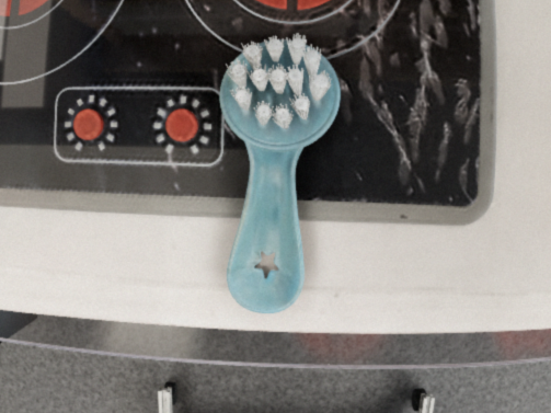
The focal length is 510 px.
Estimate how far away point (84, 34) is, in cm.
18.4
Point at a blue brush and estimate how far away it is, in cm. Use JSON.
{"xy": [275, 80], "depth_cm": 15.6}
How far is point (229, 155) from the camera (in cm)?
18.7
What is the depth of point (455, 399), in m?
0.860
